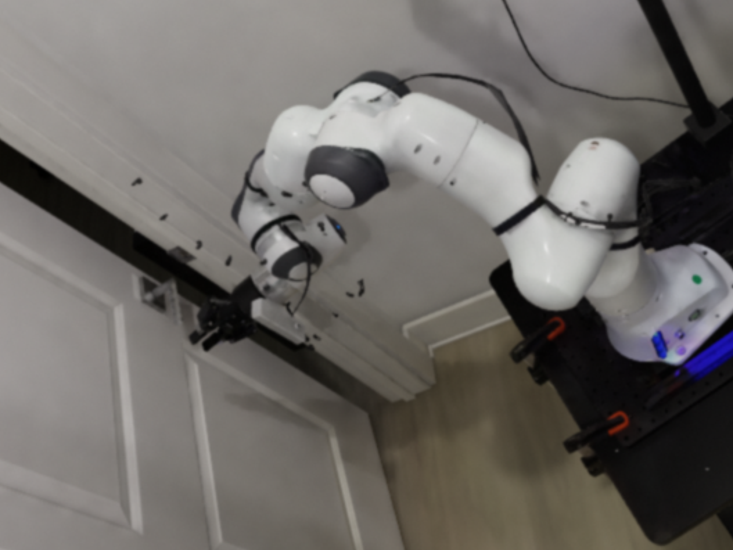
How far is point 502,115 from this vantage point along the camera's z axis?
199.5cm

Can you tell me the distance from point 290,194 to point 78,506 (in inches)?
23.88

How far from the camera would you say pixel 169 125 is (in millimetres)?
1916

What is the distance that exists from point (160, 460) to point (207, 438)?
19.3 cm

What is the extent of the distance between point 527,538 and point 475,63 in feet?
3.853

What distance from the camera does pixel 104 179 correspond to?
181.3 centimetres

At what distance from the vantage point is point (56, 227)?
6.135 ft

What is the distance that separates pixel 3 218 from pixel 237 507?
71.7 centimetres

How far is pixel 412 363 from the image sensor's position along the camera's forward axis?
259.4cm

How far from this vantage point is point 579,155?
1.317 meters

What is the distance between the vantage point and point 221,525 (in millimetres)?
1855

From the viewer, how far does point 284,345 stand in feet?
10.013

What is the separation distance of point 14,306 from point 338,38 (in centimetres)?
74.5

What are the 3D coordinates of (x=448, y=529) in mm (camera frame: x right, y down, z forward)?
(209, 649, 2480)

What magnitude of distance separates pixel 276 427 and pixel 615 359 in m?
0.913

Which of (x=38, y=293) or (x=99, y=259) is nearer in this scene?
(x=38, y=293)

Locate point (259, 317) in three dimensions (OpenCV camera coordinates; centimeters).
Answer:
(-18.9, 7.6, 171.7)

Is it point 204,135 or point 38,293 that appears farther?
point 204,135

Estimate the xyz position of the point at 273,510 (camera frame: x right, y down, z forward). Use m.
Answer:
(-0.195, 0.495, 2.051)

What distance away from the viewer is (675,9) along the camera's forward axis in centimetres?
180.0
